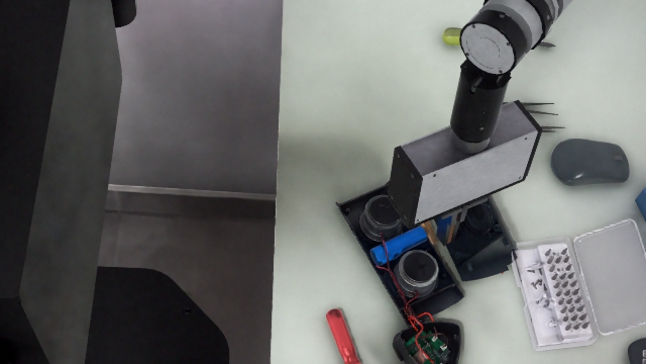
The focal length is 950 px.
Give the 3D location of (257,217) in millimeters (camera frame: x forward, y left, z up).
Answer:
(1936, 132, -73)

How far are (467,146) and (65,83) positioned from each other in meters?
0.408

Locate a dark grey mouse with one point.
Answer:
(579, 155)

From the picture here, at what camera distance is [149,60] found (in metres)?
1.480

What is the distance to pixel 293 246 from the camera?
107.4 cm

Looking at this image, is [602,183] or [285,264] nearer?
[285,264]

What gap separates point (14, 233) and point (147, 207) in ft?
4.494

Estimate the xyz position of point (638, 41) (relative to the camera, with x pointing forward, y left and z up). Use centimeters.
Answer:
(126.7, -41.9, 18.6)

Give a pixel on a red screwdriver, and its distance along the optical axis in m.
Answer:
(345, 343), 1.007 m

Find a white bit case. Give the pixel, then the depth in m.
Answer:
(609, 262), 1.065 m

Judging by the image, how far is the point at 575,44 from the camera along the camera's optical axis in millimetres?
1255

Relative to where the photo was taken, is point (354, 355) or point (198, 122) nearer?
point (354, 355)

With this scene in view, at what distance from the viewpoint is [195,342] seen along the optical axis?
1.477 m

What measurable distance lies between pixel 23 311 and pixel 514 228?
2.260 ft

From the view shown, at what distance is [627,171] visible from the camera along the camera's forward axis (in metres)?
1.147

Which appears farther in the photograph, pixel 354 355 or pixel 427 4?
pixel 427 4

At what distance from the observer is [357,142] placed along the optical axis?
1150mm

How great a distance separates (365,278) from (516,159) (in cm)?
22.6

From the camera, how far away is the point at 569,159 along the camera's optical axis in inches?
44.85

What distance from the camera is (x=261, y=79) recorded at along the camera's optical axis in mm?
1519
